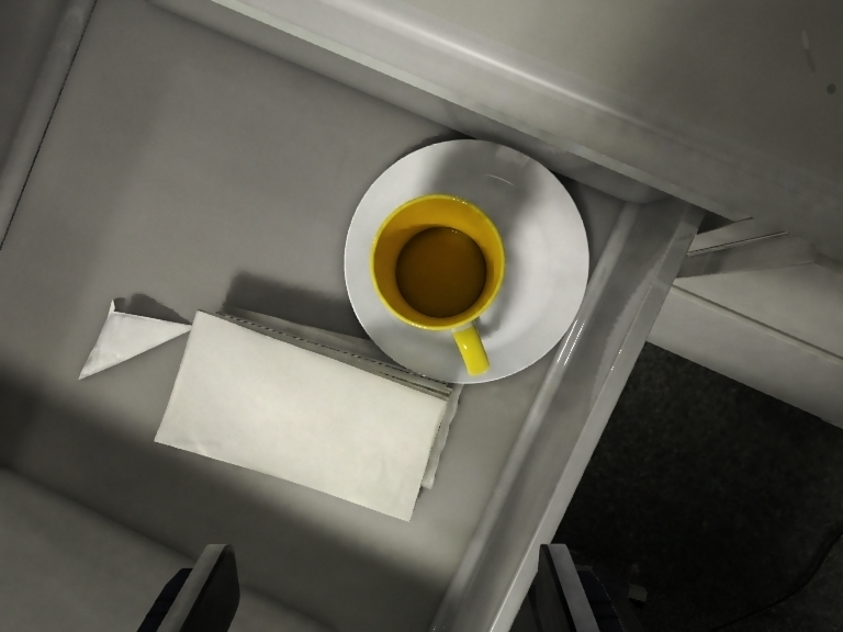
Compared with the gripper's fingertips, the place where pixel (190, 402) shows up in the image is higher.
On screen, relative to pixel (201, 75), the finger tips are lower.
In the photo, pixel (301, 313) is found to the left of the gripper.
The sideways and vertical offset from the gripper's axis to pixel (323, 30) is 0.036 m left and 0.169 m up.
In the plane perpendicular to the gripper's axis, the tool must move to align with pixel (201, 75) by 0.177 m left and 0.187 m up.
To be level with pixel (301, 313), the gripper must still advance 0.249 m.
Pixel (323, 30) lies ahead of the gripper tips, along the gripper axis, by 0.121 m.
